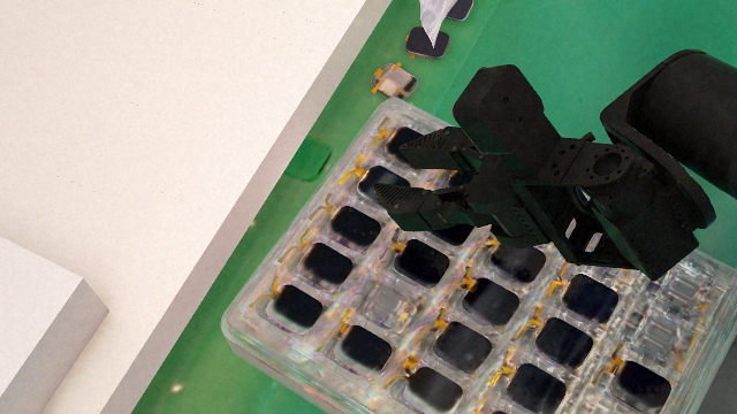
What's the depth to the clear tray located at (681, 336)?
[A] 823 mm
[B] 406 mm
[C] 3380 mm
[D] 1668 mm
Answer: A
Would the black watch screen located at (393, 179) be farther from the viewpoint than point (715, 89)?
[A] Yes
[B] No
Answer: A
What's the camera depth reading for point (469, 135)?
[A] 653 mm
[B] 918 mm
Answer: A
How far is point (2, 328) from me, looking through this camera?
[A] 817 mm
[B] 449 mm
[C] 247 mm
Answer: B
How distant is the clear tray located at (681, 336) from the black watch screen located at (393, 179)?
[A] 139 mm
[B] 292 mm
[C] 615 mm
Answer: B
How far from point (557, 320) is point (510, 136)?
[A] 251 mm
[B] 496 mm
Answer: A
